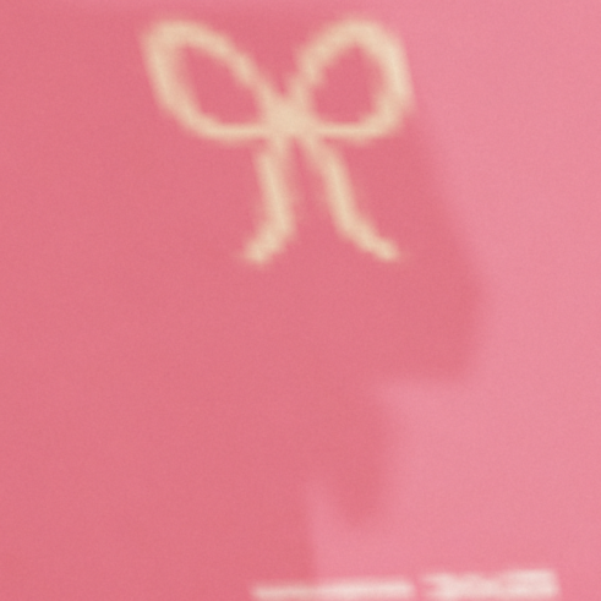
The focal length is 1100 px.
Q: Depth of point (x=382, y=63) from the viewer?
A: Point (x=382, y=63) sits about 13.4 cm away.
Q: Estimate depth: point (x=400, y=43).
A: 13.3 cm, roughly.
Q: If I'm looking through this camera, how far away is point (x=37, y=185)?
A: Depth: 14.2 cm.
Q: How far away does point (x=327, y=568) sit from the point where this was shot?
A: Depth: 15.0 cm.
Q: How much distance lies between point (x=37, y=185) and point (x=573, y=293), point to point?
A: Roughly 6.8 cm.
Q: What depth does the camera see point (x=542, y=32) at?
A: I'd estimate 13.1 cm.
